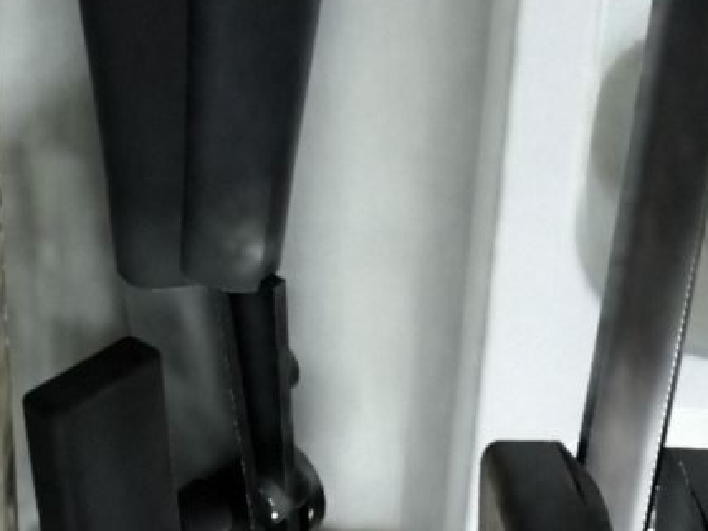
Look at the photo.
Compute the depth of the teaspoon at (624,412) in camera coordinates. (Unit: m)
0.162
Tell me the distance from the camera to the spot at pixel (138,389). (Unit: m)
0.258
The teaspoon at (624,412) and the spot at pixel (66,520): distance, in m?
0.117
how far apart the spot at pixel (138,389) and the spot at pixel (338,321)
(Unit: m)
0.039
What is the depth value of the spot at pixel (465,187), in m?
0.264
